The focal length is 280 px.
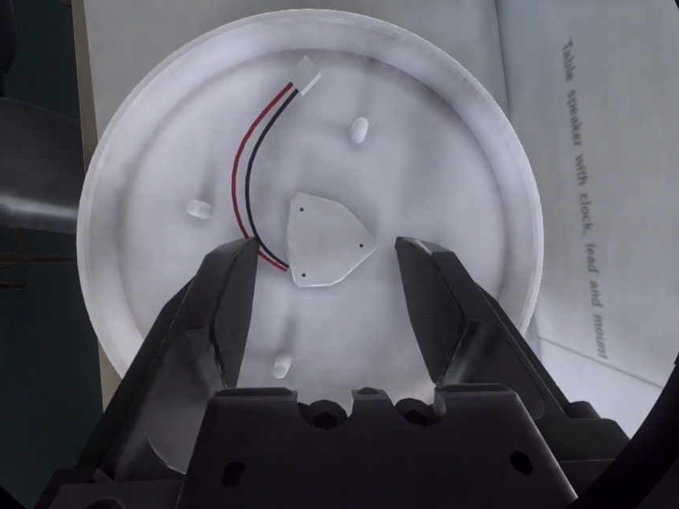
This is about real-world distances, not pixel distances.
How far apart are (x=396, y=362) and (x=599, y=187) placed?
129mm

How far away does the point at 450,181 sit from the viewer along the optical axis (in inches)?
4.77

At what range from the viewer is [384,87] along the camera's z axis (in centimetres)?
11.7

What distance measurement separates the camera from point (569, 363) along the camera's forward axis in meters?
0.175

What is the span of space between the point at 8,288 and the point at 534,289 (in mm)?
1214

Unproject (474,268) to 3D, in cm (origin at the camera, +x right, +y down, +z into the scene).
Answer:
(5.8, 0.6, 12.4)

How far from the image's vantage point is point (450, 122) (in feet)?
0.394

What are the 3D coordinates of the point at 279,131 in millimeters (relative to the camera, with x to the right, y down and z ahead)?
(-25, -50, 115)

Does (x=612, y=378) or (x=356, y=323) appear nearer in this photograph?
(x=356, y=323)

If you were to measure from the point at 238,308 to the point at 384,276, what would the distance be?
64mm

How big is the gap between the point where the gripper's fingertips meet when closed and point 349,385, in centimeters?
6.1

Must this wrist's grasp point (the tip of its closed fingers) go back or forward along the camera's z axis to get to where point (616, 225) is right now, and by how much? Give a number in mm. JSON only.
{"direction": "forward", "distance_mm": 25}

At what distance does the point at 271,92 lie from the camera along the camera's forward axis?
114 mm

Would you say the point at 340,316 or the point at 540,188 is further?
the point at 540,188

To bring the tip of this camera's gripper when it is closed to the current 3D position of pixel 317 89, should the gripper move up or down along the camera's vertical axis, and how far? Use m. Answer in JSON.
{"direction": "up", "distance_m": 0.063}

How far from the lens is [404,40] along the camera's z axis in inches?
4.03

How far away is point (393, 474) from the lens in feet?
0.083

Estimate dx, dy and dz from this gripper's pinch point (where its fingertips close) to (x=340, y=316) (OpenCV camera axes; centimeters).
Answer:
(0.4, 3.0, 0.9)

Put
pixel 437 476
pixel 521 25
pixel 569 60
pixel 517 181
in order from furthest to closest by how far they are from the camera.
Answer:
pixel 521 25, pixel 569 60, pixel 517 181, pixel 437 476

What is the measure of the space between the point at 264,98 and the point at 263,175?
0.031 m

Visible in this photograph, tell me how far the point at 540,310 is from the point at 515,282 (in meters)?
0.099

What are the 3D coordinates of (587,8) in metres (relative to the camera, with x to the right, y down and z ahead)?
(0.113, -0.114, 0.134)

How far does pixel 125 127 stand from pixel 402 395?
0.149 meters

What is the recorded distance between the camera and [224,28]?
9.7 cm

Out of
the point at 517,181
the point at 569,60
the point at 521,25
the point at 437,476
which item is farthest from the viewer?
the point at 521,25

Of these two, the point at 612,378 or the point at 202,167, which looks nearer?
the point at 202,167

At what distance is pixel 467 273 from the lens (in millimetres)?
74
